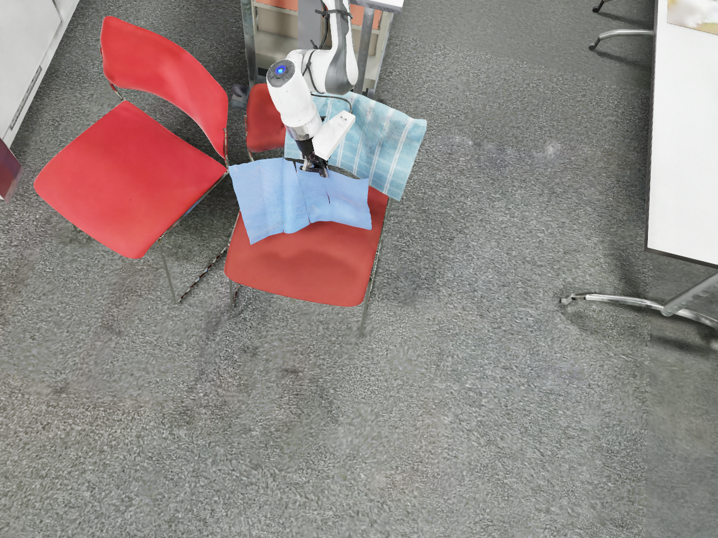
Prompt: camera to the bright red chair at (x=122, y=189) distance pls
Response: 1.95 m

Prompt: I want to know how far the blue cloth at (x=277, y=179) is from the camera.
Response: 1.75 m

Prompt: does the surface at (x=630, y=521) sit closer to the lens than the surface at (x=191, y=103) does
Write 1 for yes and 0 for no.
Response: 0

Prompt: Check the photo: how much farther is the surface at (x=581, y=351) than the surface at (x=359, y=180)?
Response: 0.72 m

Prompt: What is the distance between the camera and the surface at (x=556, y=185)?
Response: 2.63 m

